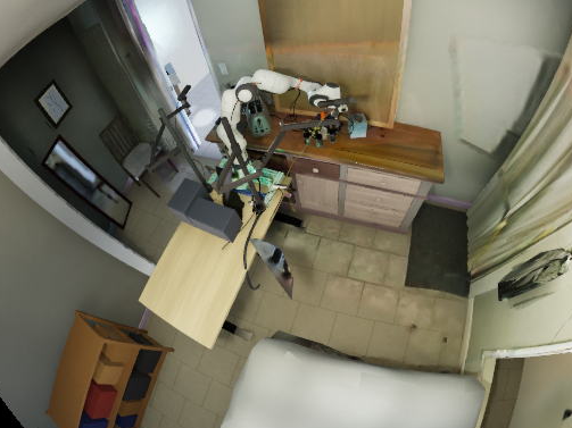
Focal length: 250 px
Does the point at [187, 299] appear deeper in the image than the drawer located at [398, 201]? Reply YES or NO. NO
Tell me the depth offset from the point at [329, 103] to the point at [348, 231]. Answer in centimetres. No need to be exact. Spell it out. one hundred twenty-four centimetres
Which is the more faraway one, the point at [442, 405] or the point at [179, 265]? the point at [179, 265]
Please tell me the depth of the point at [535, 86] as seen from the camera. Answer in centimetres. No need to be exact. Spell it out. eighty-nine centimetres
